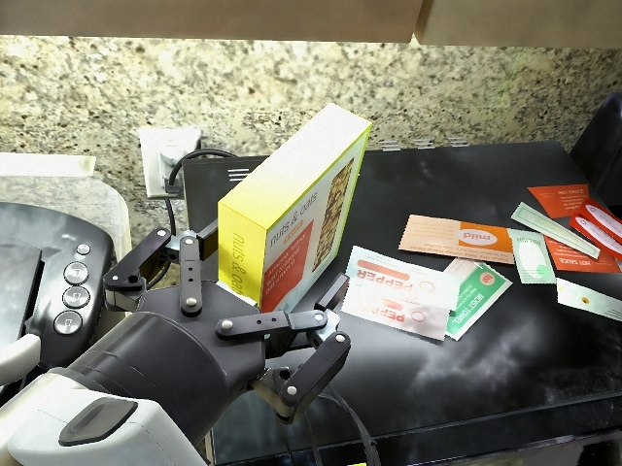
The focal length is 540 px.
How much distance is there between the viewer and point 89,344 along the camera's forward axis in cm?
45.5

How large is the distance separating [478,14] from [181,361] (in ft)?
0.68

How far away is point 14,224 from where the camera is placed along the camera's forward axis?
476 mm

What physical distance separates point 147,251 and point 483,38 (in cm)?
22.8

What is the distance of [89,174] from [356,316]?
30.3 cm

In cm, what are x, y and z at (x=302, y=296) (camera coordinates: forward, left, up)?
(48.9, 0.7, -5.7)

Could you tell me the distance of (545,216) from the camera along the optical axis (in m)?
0.60

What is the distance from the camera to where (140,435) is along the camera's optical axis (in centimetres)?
18.8

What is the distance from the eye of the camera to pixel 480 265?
54.1 centimetres

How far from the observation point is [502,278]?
0.53 m

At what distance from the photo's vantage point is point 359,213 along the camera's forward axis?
567 mm

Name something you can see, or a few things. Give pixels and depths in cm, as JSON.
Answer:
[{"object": "packet", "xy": [373, 262], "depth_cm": 52.3}]

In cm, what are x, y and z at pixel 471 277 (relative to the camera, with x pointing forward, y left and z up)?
(52.8, -15.6, -4.3)

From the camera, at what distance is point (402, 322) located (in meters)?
0.48

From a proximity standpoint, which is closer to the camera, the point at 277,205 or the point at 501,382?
the point at 277,205

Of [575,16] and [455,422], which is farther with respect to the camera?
[455,422]

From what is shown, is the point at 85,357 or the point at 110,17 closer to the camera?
the point at 110,17

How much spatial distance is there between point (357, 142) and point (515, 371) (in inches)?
9.68
